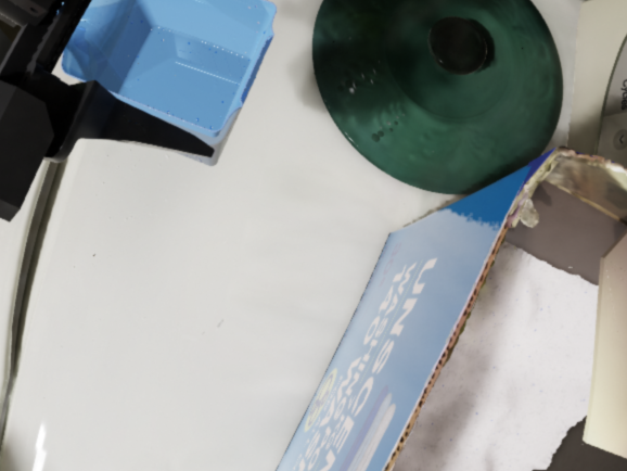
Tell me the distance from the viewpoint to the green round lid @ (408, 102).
18.2 inches

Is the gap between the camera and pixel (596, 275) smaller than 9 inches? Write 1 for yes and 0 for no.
0

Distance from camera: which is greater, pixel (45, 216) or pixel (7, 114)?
pixel (45, 216)

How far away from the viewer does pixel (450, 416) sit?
15.1 inches

